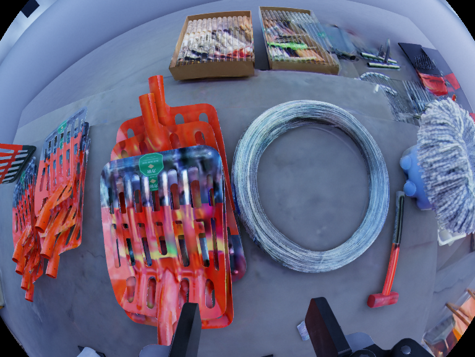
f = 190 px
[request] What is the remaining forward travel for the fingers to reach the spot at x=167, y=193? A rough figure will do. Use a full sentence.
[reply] Ignoring sideways offset, the spot at x=167, y=193 is ahead of the fingertips along the approach axis by 32 cm.
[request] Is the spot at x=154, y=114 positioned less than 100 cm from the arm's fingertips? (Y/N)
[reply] Y.
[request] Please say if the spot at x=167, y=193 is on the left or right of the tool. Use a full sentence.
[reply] Compared with the jaws, the spot at x=167, y=193 is off to the left.
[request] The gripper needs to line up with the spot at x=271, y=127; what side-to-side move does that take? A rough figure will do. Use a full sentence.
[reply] The lateral offset of the spot at x=271, y=127 from the gripper fingertips is 7 cm to the right.
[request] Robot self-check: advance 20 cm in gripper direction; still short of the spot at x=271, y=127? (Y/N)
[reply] Y.
